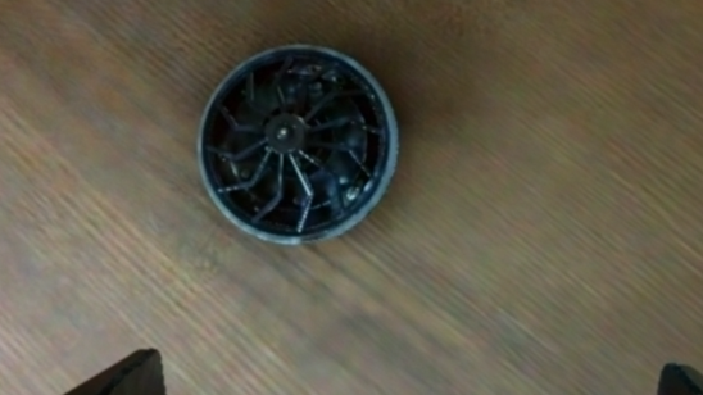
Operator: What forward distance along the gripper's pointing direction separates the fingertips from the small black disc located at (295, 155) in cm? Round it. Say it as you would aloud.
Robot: Five centimetres
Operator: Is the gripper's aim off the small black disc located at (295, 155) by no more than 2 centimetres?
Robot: No
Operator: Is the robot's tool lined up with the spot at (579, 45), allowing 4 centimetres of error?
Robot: No
